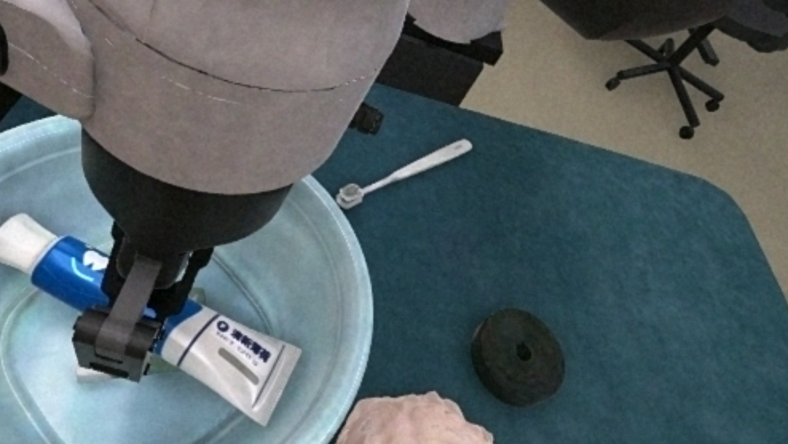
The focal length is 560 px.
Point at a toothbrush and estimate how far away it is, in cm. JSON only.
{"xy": [350, 195], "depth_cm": 49.9}
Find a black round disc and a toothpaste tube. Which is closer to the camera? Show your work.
Black round disc: pixel (517, 380), depth ~ 44.5 cm
Toothpaste tube: pixel (236, 374), depth ~ 34.0 cm
Comparison: 34.0 < 44.5
Answer: toothpaste tube
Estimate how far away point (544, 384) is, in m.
0.453
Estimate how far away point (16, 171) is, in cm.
33.1
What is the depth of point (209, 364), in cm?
33.4
